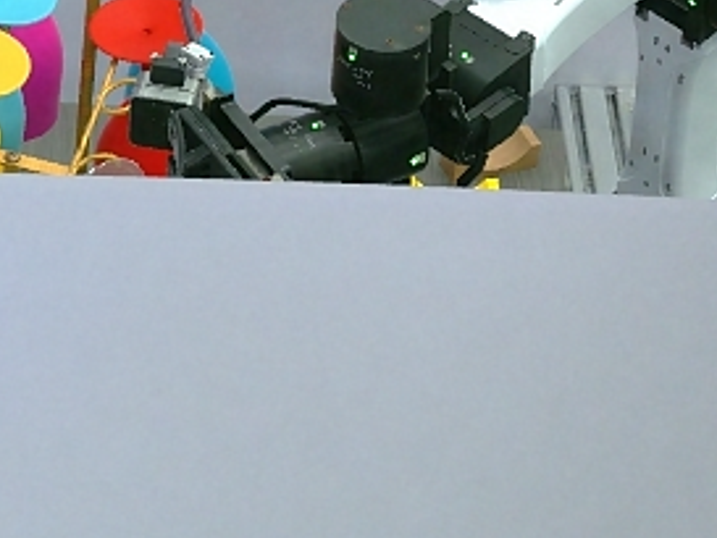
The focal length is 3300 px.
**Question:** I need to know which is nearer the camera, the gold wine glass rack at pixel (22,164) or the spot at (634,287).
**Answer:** It looks like the spot at (634,287) is nearer.

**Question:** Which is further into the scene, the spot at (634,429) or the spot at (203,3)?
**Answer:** the spot at (203,3)

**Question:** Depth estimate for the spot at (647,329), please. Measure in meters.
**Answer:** Depth: 1.23 meters.

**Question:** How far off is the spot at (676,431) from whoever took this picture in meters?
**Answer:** Somewhere near 1.27 meters.

